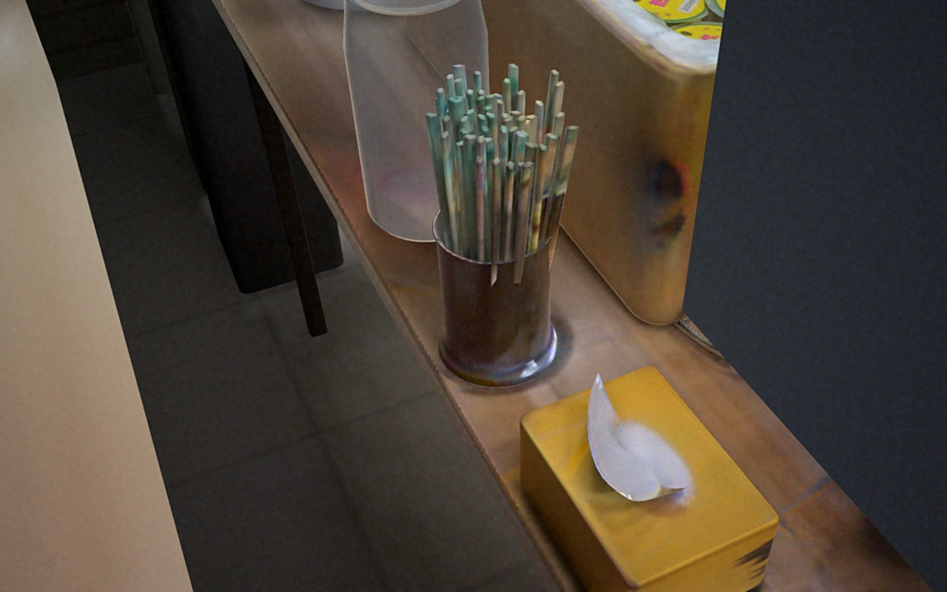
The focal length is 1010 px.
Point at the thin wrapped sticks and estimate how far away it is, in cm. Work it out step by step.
Position in the image: (515, 201)
Edge pixels: (435, 182), (572, 160)
Size in pixels = √((572 − 435)² + (182 − 160)²) = 139 px
True size ≈ 10.0 cm
Depth = focal length × true size / size in pixels = 1010 × 10.0 / 139 = 72.7 cm
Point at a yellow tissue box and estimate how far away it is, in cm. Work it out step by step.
Position in the image: (617, 493)
Edge pixels: (561, 549), (722, 449)
Size in pixels = √((722 − 561)² + (549 − 449)²) = 190 px
True size ≈ 12.5 cm
Depth = focal length × true size / size in pixels = 1010 × 12.5 / 190 = 66.4 cm
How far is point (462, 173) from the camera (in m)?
0.675
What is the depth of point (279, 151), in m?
1.614
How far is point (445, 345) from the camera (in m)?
0.817
